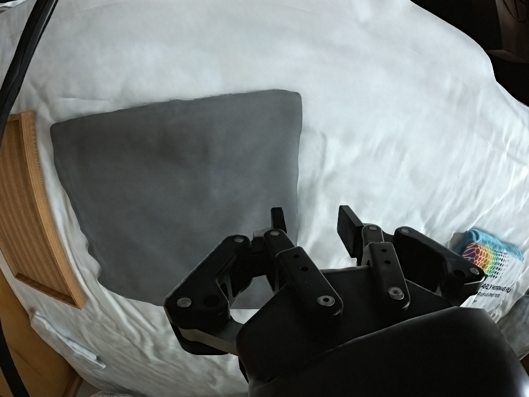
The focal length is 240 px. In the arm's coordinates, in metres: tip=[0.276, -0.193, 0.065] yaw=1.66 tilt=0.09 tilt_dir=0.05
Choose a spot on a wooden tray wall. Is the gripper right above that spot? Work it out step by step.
Wooden tray wall: at (30, 158)
Going straight down, the gripper lands at: (296, 177)
Offset right in the image ≈ -0.359 m
Offset up in the image ≈ 0.054 m
Image right, in the arm's axes = (cos(yaw), sin(yaw)) = (cos(1.66), sin(1.66)) = (-0.089, 0.996)
Image up, in the arm's axes = (-sin(yaw), cos(yaw)) = (-0.996, -0.089)
Move = offset right × image right + offset up × image up = -0.359 × (-0.089, 0.996) + 0.054 × (-0.996, -0.089) = (-0.022, -0.362) m
New position = tip + move = (0.276, -0.193) + (-0.022, -0.362) = (0.254, -0.555) m
Length of the move = √((-0.022)² + (-0.362)²) = 0.363 m
Lined up (within 0.02 m)? 0.363 ≥ 0.02, so no
